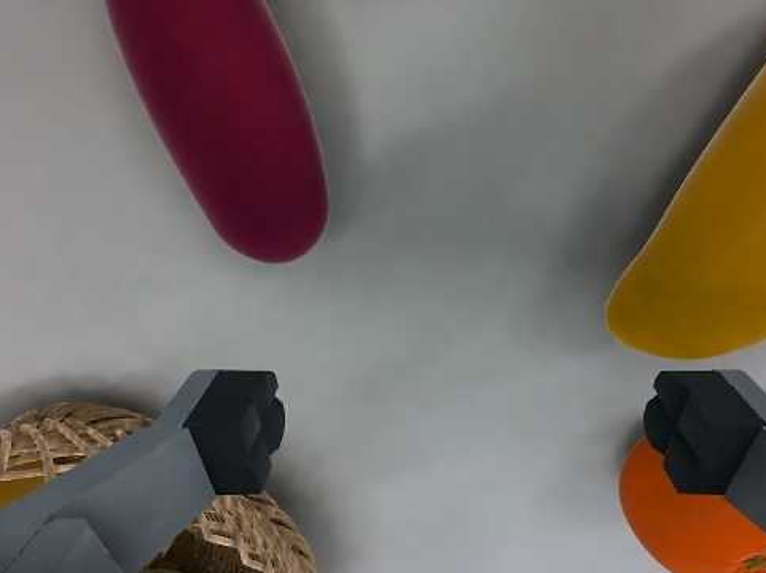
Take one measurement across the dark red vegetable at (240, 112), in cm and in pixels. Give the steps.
Real size ≈ 4.1 cm
Edges: (164, 145), (302, 86)
Size in the image = √((302 - 164)² + (145 - 86)²) = 150 px
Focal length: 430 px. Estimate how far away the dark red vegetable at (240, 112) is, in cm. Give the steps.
Distance = focal length · real size / size in the image = 430 · 4.1 / 150 = 11.8 cm
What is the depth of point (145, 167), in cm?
15.5
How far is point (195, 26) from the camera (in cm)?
10.1
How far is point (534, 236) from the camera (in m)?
0.163
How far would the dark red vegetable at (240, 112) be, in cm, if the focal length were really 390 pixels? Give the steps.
Distance = focal length · real size / size in the image = 390 · 4.1 / 150 = 10.7 cm
